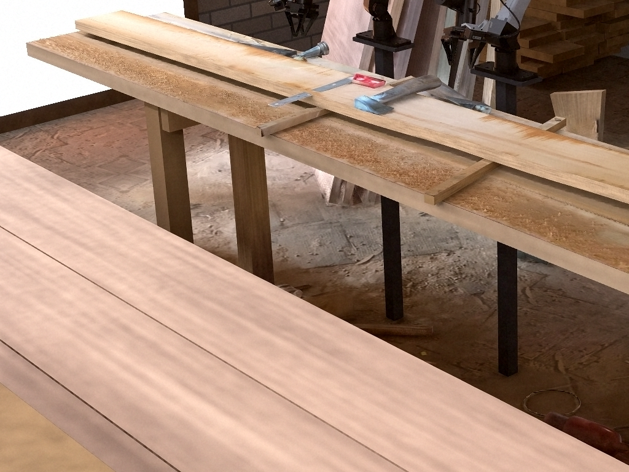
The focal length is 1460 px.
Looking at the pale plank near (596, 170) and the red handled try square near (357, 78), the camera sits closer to the pale plank.
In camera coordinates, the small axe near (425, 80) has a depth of 4.02 m.
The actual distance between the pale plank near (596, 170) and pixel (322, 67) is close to 1.18 m.
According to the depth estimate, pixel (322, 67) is 4.32 m from the camera.
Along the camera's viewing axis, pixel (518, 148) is 3.56 m out.
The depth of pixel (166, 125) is 4.41 m.
